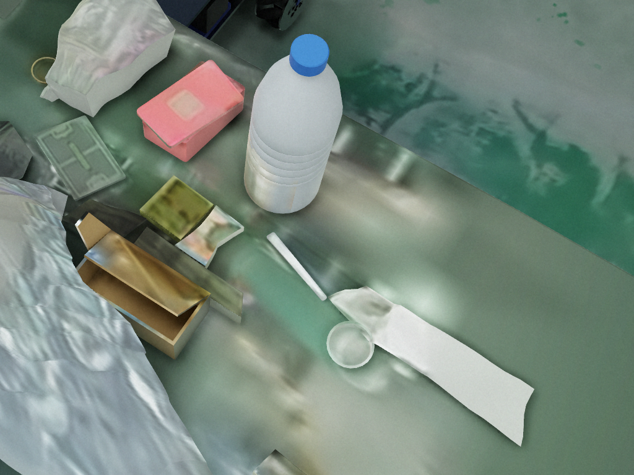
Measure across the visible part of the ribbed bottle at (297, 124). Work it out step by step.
Physical size: about 7.8 cm
Edge pixels: (252, 110), (335, 136)
Apparent size = sqrt((335 - 252)^2 + (136 - 110)^2) = 87 px
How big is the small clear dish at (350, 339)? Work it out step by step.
Physical size: about 4.7 cm
Edge pixels: (328, 333), (372, 355)
Apparent size = sqrt((372 - 328)^2 + (355 - 333)^2) = 49 px
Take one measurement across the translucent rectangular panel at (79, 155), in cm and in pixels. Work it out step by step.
Physical size: about 5.7 cm
Edge pixels: (55, 171), (102, 141)
Apparent size = sqrt((102 - 55)^2 + (171 - 141)^2) = 56 px
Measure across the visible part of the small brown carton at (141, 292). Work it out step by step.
Physical size: about 12.6 cm
Edge pixels: (84, 254), (196, 329)
Apparent size = sqrt((196 - 84)^2 + (329 - 254)^2) = 135 px
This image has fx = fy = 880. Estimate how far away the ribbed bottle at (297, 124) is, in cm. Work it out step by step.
Distance = focal length * physical size / apparent size = 880 * 7.8 / 87 = 78.9 cm
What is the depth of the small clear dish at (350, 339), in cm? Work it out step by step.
Distance = focal length * physical size / apparent size = 880 * 4.7 / 49 = 84.4 cm
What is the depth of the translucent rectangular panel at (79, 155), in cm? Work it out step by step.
Distance = focal length * physical size / apparent size = 880 * 5.7 / 56 = 89.6 cm
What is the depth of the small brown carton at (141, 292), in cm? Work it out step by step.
Distance = focal length * physical size / apparent size = 880 * 12.6 / 135 = 82.1 cm
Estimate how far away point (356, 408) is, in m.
0.859
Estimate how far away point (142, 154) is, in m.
0.926
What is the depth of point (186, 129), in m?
0.884
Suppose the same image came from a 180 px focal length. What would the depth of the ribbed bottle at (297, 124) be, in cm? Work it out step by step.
Distance = focal length * physical size / apparent size = 180 * 7.8 / 87 = 16.1 cm
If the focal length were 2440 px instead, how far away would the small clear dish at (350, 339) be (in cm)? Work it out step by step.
Distance = focal length * physical size / apparent size = 2440 * 4.7 / 49 = 234.0 cm
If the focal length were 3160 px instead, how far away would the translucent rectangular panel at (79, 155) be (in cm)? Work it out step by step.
Distance = focal length * physical size / apparent size = 3160 * 5.7 / 56 = 321.6 cm
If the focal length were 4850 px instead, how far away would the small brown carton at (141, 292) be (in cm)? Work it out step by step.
Distance = focal length * physical size / apparent size = 4850 * 12.6 / 135 = 452.7 cm
